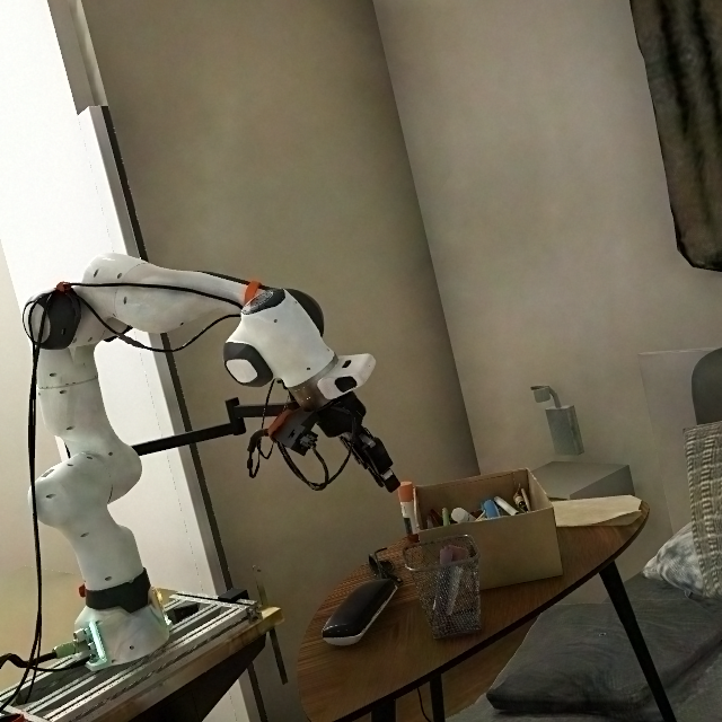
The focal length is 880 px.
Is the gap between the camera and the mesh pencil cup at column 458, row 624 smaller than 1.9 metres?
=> Yes
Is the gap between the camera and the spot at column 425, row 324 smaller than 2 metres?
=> No
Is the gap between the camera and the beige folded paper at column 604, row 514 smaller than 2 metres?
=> Yes
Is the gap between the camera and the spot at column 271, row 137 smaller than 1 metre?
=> No
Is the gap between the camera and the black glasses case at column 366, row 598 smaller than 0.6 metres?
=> No
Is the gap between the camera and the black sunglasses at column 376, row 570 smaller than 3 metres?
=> Yes
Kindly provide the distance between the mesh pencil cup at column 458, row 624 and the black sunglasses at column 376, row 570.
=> About 0.28 metres
